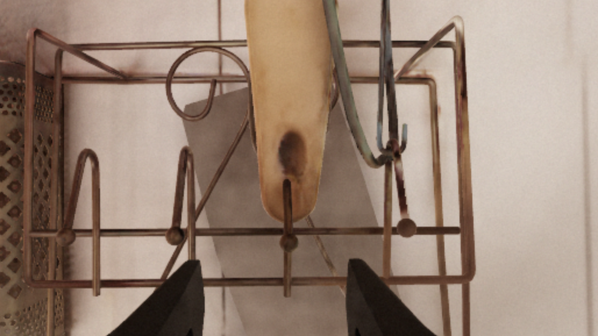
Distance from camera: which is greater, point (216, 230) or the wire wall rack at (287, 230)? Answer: Point (216, 230), I'd say.
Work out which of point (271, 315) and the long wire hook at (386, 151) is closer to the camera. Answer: Should be the long wire hook at (386, 151).
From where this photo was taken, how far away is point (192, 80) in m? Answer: About 0.287 m from the camera.
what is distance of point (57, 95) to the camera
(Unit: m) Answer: 0.230 m, roughly.
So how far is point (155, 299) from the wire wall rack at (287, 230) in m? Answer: It's about 0.076 m.
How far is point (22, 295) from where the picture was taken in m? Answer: Depth: 0.237 m.
